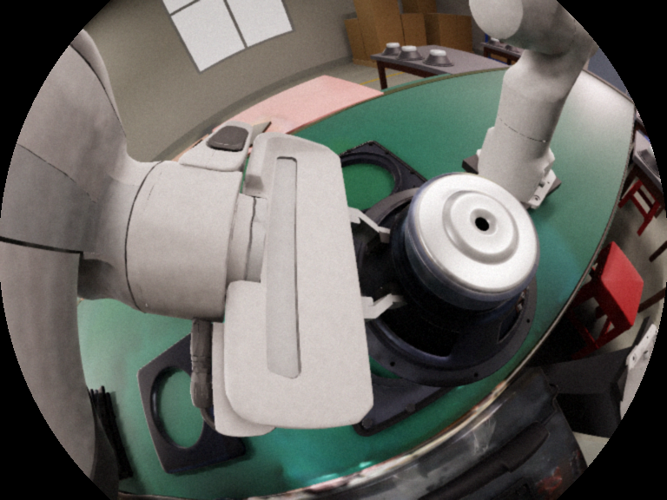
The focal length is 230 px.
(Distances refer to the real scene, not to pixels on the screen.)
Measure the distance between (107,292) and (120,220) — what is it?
0.146ft

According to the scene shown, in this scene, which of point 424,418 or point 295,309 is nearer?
point 295,309

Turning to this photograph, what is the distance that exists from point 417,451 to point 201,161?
40.3 cm

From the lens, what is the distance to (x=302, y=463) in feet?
0.83

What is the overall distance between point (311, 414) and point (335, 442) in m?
0.29

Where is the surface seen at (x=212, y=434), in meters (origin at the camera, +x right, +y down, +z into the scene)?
(-0.219, 0.333, 0.281)

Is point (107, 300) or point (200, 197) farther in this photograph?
point (107, 300)

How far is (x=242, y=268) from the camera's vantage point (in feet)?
0.33

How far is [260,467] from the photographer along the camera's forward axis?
256 mm

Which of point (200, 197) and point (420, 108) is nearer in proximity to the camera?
point (200, 197)

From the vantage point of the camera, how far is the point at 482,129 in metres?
0.56

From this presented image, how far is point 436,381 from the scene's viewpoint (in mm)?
153

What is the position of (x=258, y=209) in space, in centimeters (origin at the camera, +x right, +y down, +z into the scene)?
(-3.8, -2.0, 11.1)

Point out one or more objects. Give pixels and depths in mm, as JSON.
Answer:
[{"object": "stool", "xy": [591, 286], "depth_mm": 471}]

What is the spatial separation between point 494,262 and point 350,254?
88 mm

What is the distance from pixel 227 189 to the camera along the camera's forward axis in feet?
0.30

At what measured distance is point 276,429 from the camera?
29.4 centimetres

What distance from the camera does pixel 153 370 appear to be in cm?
37.3
